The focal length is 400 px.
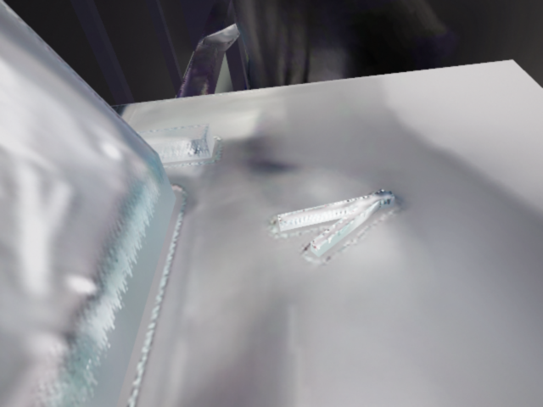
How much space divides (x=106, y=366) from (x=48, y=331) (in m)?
0.027

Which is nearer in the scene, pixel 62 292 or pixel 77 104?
pixel 62 292

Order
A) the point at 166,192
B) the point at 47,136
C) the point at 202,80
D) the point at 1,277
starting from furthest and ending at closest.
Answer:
the point at 202,80 → the point at 166,192 → the point at 47,136 → the point at 1,277

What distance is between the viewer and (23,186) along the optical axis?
12.4 cm

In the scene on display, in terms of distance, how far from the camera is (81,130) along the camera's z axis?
0.507 ft

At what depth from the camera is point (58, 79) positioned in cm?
15.5

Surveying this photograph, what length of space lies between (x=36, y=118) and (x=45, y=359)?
0.081 metres

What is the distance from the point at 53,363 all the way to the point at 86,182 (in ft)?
0.210

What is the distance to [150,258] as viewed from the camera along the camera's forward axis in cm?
17.4

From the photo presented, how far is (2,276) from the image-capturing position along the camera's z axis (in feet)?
0.354

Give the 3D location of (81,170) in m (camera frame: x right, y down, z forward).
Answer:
(-0.070, -0.012, 0.147)

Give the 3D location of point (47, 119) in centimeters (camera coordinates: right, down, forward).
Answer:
(-8.1, -3.0, 14.2)

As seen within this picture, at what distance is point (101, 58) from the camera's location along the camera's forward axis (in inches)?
37.78

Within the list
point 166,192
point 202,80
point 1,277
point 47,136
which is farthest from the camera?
point 202,80

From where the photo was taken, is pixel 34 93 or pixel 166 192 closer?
pixel 34 93

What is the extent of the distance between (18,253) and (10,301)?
1.4 centimetres

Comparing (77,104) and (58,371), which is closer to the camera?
(58,371)

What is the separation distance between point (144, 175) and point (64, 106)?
0.042 metres

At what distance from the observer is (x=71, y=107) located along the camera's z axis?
15.5 cm

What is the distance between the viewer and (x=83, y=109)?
0.526ft

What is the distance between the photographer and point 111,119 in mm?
173

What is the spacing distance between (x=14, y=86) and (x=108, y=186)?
0.045 metres

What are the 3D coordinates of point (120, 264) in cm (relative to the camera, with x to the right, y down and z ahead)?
(-5.6, 2.2, 14.7)
